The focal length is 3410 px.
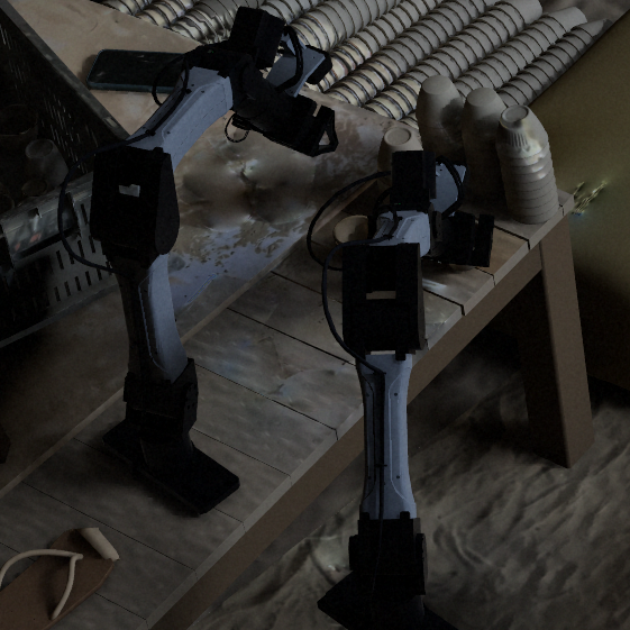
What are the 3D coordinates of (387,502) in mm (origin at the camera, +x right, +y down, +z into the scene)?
(86, 220, 3997)

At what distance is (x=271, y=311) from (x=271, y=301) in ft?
0.065

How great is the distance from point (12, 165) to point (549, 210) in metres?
0.774

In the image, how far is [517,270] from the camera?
459.4cm

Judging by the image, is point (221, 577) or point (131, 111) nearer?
point (221, 577)

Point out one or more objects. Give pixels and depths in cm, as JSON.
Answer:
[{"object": "sandal", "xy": [39, 584], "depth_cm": 421.4}]

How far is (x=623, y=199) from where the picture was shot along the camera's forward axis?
16.078ft

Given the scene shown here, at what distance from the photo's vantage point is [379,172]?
4.439 metres

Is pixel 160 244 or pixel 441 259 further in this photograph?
pixel 441 259

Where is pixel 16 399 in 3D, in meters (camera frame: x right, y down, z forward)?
(-0.390, 0.110, 4.454)

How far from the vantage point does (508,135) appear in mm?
4493

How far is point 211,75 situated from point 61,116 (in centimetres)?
56.0

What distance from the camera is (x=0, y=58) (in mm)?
4858

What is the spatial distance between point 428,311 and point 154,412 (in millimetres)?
432

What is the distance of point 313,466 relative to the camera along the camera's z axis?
171.69 inches

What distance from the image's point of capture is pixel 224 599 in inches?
189.86

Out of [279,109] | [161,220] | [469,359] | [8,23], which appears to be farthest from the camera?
[469,359]

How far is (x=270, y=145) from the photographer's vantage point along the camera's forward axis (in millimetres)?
4753
